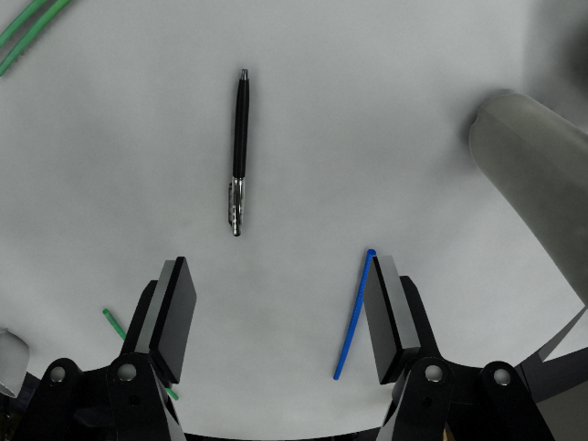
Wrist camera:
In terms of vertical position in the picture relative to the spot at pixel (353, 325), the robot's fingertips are further up.
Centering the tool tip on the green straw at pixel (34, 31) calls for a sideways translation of 173 millimetres left.
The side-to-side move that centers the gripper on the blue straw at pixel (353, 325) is 77 millimetres right.
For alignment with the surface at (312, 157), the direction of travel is right.
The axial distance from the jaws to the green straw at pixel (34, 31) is 123 millimetres.
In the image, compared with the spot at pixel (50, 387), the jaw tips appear higher.
